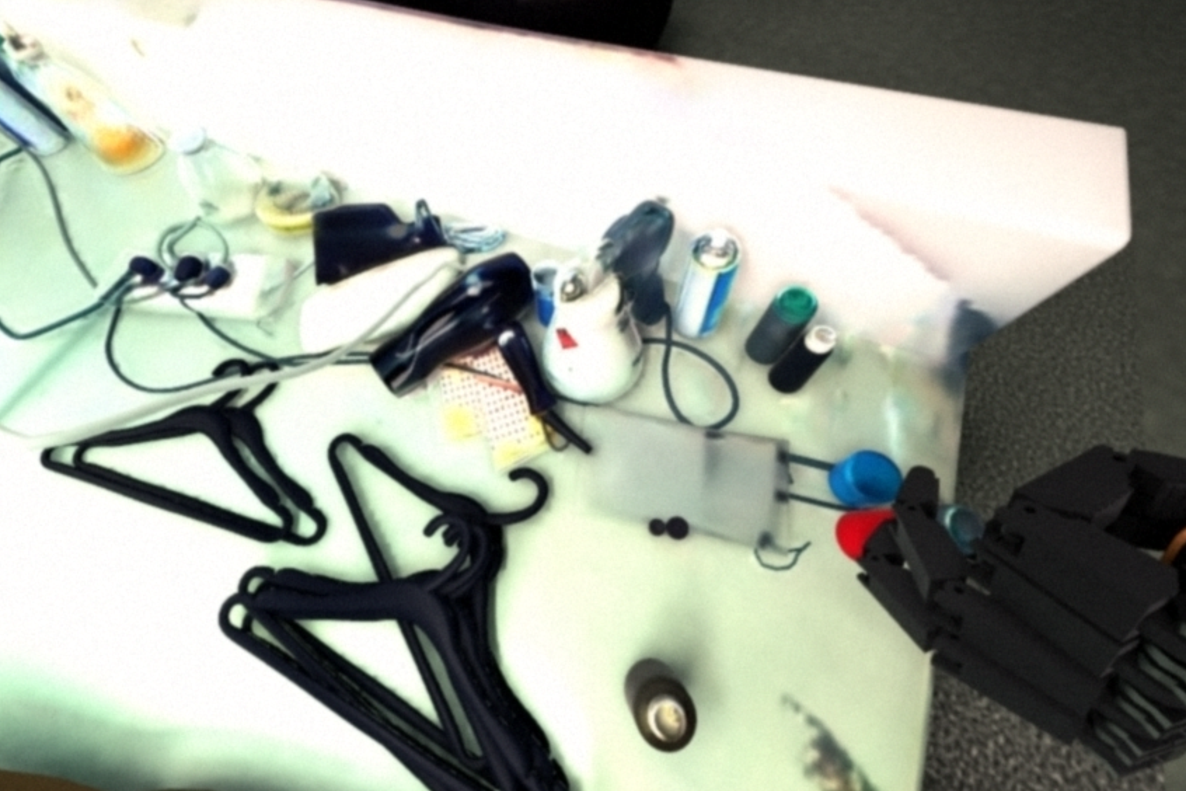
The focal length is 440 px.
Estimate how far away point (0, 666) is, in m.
0.452
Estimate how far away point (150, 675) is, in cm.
43.7
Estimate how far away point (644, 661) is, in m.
0.394
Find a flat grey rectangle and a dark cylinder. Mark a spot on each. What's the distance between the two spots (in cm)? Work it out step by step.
Flat grey rectangle: pixel (697, 480), depth ≈ 45.9 cm
Dark cylinder: pixel (780, 337), depth ≈ 46.6 cm
Gap across the image ≈ 17.6 cm
Depth gap = 46.6 − 45.9 = 0.7 cm
Straight-line distance = √(gap across the image² + depth gap²) = √(17.6² + 0.7²) = 17.6 cm
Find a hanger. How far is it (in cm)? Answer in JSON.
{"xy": [241, 415], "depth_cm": 54.4}
